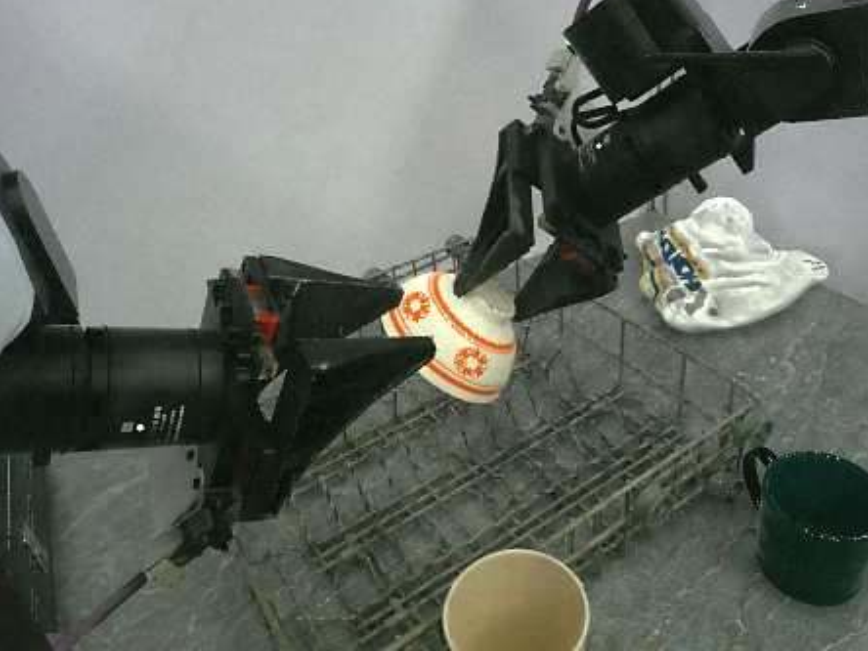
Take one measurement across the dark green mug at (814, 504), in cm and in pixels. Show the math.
Physical size ≈ 11.7 cm
Edges: (805, 603), (820, 451)
Apparent size = √((820 - 805)² + (603 - 451)²) = 153 px
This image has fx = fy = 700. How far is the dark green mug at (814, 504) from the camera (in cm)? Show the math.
Depth = focal length × physical size / apparent size = 700 × 11.7 / 153 = 53.5 cm
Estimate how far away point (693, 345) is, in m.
0.84
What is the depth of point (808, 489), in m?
0.58
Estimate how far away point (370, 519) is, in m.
0.65
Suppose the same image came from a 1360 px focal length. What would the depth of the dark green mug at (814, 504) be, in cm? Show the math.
Depth = focal length × physical size / apparent size = 1360 × 11.7 / 153 = 104.0 cm
